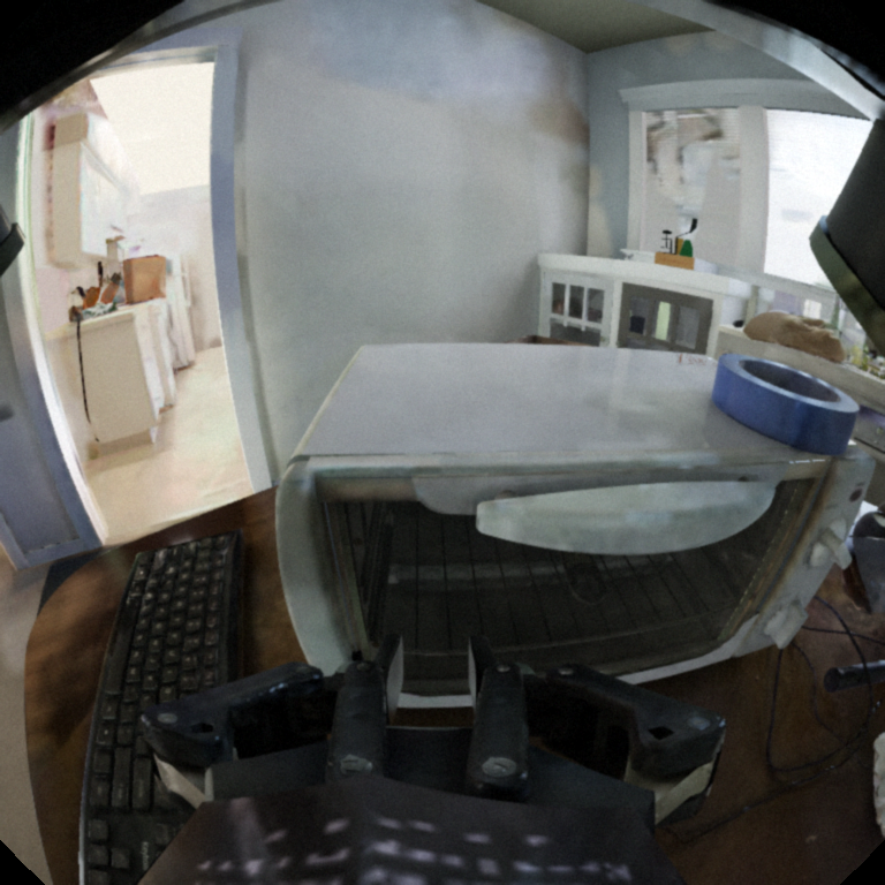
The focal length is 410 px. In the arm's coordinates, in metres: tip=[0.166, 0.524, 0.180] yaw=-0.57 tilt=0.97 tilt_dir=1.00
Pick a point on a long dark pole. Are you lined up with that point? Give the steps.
Long dark pole: pixel (841, 677)
Spot straight below the gripper: (438, 759)
Offset right in the image ~ 0.296 m
Offset up in the image ~ -0.032 m (as if seen from straight overhead; perspective puts the point's pixel above the landing spot)
Image right, in the arm's axes = (cos(yaw), sin(yaw)) = (cos(-0.57), sin(-0.57)) = (0.842, -0.540)
Image up, in the arm's axes = (-sin(yaw), cos(yaw)) = (0.540, 0.842)
Move = offset right * image right + offset up * image up = 0.296 * (0.842, -0.540) + (-0.032) * (0.540, 0.842) = (0.232, -0.187) m
Target = tip + move = (0.166, 0.524) + (0.232, -0.187) = (0.398, 0.337) m
Distance to move = sqrt(0.232**2 + (-0.187)**2) = 0.298 m
Lined up (within 0.02 m)? 0.298 >= 0.02, so no
